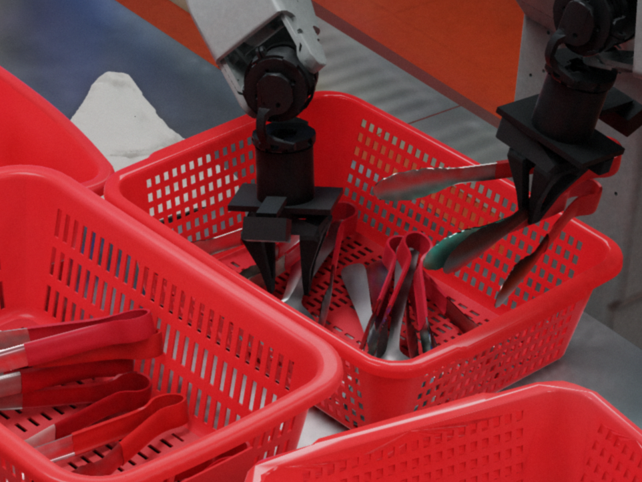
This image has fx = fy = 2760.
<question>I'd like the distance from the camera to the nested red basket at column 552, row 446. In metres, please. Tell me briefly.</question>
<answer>The camera is 2.32 meters from the nested red basket at column 552, row 446.</answer>
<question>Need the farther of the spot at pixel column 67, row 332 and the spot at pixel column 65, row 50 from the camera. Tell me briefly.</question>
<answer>The farther one is the spot at pixel column 65, row 50.</answer>
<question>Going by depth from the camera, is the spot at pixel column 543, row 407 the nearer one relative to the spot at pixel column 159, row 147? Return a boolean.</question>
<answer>True</answer>
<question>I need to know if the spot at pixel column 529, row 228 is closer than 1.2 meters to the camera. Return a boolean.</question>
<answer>False</answer>
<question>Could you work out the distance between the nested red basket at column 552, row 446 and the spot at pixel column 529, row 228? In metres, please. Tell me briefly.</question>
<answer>The distance is about 0.45 meters.</answer>
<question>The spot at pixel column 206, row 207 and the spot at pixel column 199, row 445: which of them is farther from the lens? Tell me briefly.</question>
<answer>That's the spot at pixel column 206, row 207.</answer>
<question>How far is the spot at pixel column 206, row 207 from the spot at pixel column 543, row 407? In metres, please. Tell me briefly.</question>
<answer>The distance is about 0.60 meters.</answer>
